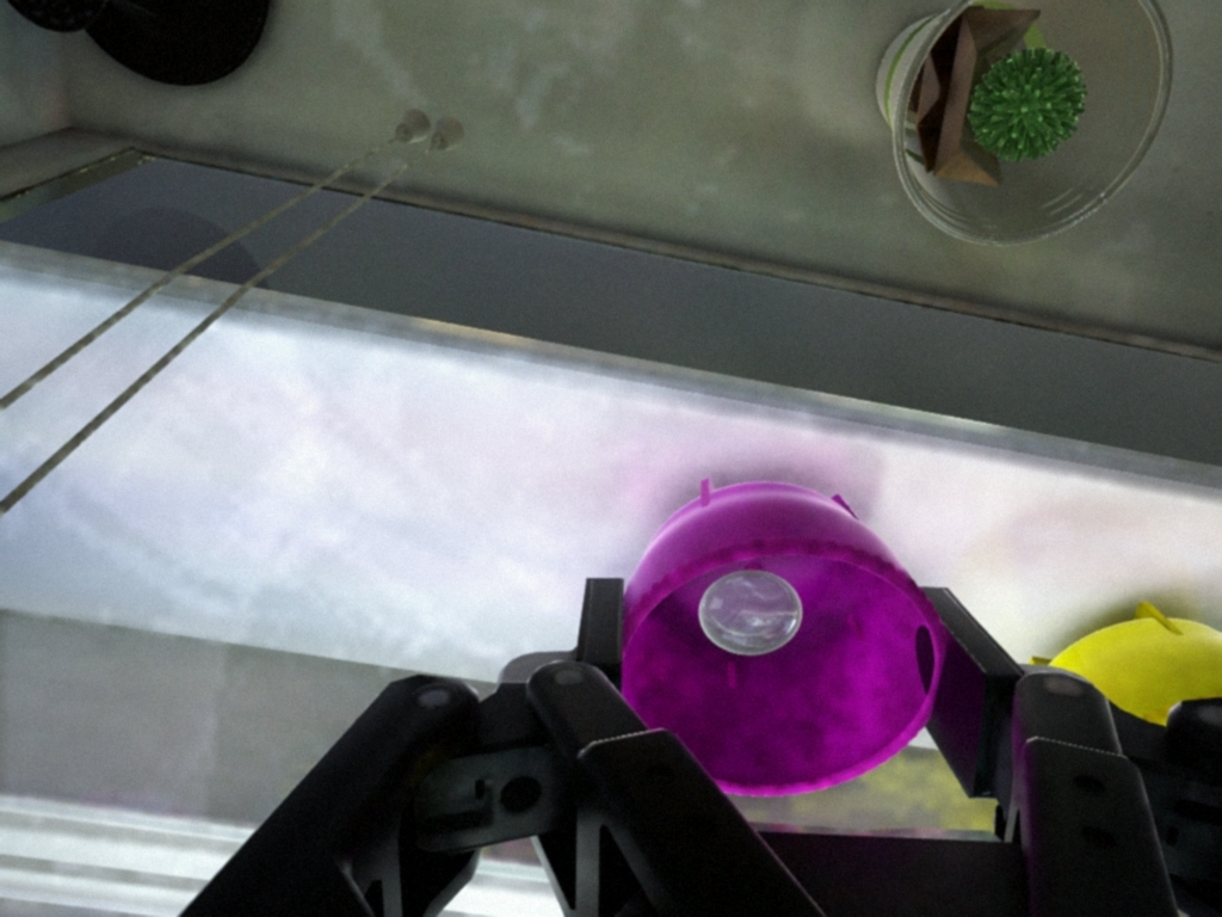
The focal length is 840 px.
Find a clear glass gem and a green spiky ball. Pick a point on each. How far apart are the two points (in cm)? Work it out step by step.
Clear glass gem: pixel (754, 620), depth ≈ 17.2 cm
Green spiky ball: pixel (1034, 121), depth ≈ 30.6 cm
Gap in the image plane ≈ 19.9 cm
Depth gap = 30.6 − 17.2 = 13.4 cm
Straight-line distance = √(gap in the image plane² + depth gap²) = √(19.9² + 13.4²) = 24.0 cm
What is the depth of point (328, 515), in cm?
18.3
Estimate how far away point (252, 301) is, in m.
0.163
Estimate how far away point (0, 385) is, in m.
0.169
